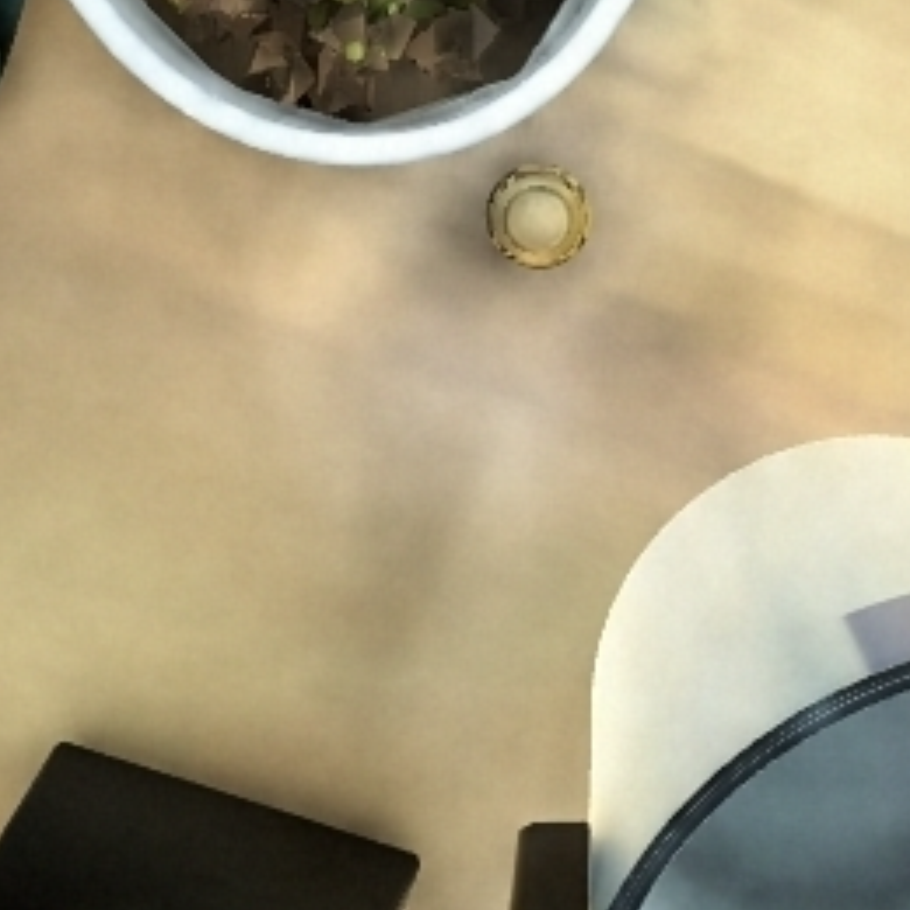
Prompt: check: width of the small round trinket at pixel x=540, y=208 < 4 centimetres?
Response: Yes.

